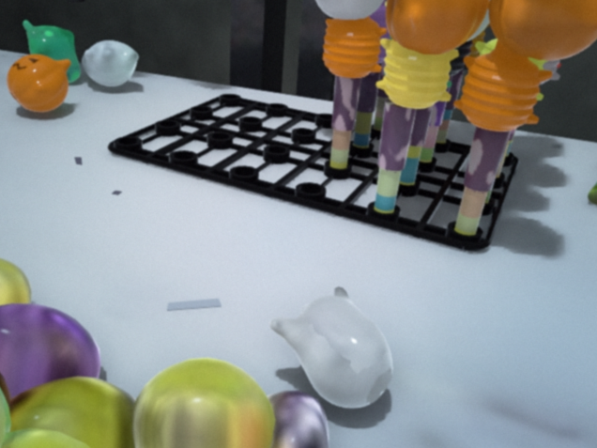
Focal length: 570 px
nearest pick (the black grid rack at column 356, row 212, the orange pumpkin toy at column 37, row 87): the black grid rack
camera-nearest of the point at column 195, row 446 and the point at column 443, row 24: the point at column 195, row 446
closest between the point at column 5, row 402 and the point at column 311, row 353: the point at column 5, row 402
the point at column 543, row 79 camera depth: 0.210 m
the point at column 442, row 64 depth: 0.219 m
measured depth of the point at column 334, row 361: 0.146 m
